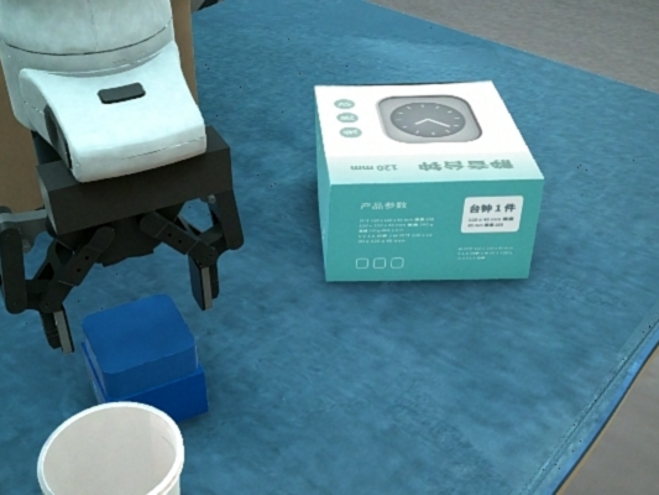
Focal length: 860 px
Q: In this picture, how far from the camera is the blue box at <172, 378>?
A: 56.2 centimeters.
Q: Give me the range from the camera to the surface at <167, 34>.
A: It's 43.7 centimeters away.
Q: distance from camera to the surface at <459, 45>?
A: The camera is 110.4 centimeters from the surface at <459, 45>.
